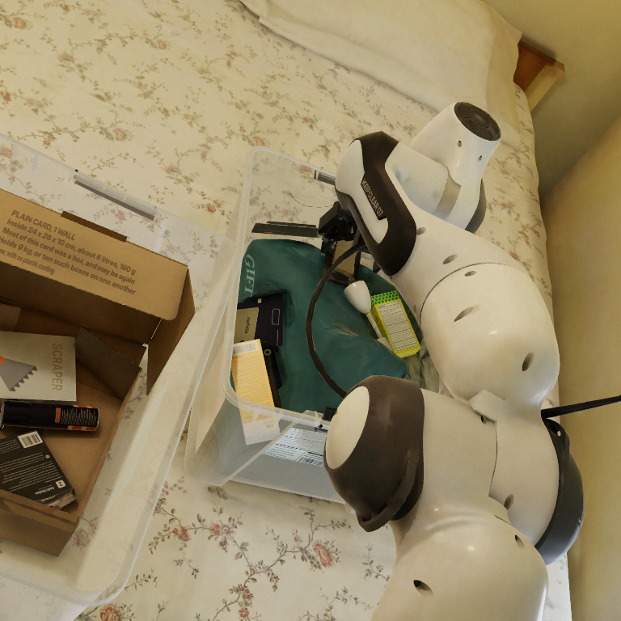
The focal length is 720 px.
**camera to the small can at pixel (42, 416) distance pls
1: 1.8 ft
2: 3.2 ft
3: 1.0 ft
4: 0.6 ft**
2

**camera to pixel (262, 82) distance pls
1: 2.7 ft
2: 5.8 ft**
2

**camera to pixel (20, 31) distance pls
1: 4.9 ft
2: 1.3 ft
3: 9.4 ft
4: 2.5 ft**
1

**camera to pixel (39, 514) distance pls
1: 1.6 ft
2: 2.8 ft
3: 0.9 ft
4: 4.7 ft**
2

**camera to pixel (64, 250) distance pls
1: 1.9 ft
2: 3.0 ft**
2

